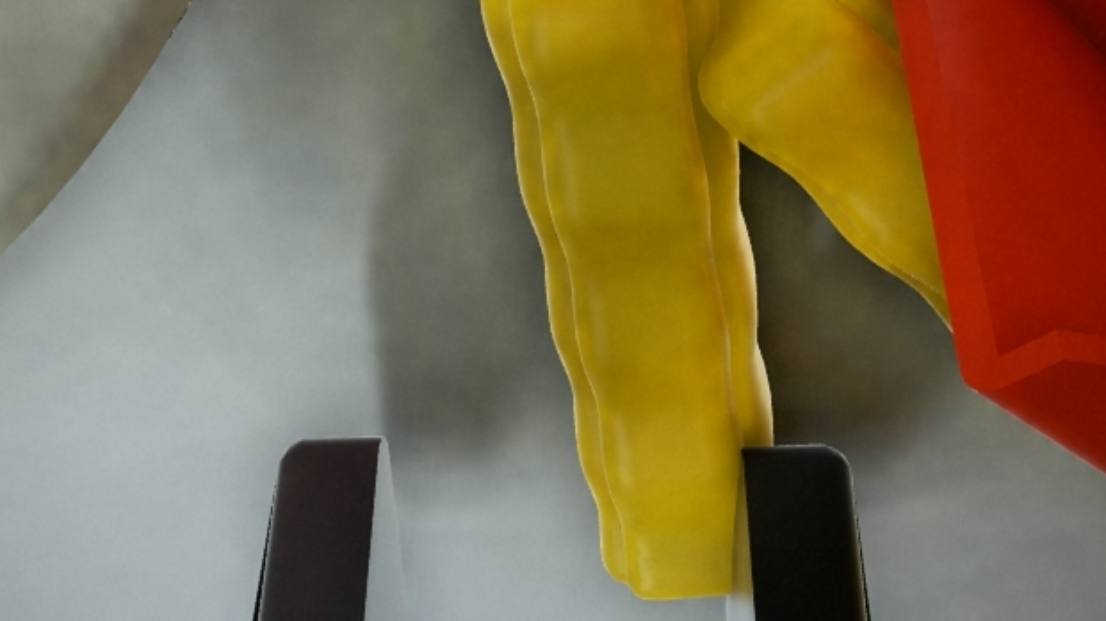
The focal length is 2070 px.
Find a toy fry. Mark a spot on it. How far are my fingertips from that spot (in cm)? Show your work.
Where the fingertips would meet: at (568, 542), depth ≈ 14.0 cm
Toy fry: at (650, 205), depth ≈ 11.7 cm
Ahead = object depth − fingertip depth = 11.7 − 14.0 = -2.3 cm
Right of the fingertips ≈ 0.5 cm
Down from the fingertips ≈ -2.2 cm
Distance = √(ahead² + right² + down²) = √((-2.3)² + 0.5² + (-2.2)²) = 3.2 cm
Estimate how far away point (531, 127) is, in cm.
11.6
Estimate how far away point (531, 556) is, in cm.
15.7
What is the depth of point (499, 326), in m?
0.141
